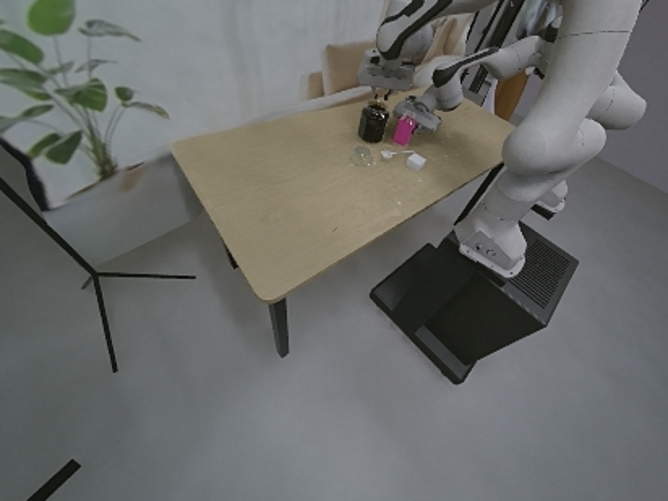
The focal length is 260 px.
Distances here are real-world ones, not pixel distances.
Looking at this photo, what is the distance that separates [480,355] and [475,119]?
3.939 ft

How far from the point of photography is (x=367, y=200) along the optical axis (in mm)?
870

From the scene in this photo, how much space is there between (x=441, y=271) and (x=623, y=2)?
2.344ft

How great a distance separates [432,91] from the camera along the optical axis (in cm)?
106.9

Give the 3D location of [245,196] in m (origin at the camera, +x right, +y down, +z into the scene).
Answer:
(-0.265, -0.164, 0.816)

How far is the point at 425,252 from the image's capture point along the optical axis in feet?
5.059

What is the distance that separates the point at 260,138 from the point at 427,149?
69.2cm

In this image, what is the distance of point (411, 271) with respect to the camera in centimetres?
145.0

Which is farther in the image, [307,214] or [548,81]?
[307,214]

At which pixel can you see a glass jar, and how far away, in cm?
(370,125), 99.9 cm

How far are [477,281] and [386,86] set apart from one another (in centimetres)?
76.9

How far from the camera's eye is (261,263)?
0.690 metres

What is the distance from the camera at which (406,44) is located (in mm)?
696

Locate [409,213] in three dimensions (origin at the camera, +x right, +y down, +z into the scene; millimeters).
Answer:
(252, -126, 858)

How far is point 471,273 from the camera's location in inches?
31.49

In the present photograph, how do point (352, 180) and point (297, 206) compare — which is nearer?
point (297, 206)

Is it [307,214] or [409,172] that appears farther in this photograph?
[409,172]

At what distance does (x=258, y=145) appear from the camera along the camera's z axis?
0.973 meters
